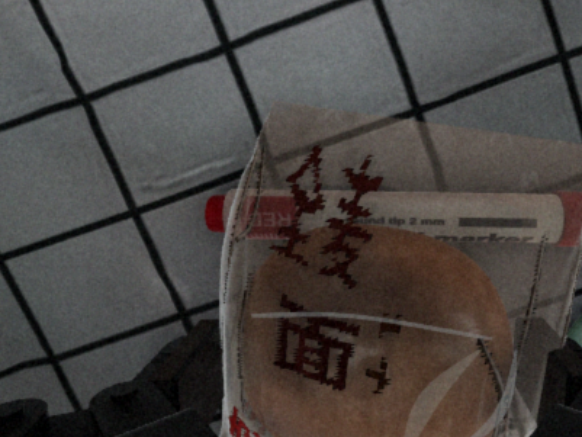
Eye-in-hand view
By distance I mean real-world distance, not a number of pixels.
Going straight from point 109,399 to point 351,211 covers 2.5 in.
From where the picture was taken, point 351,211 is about 4.4 in away.
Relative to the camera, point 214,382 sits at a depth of 5.3 in.
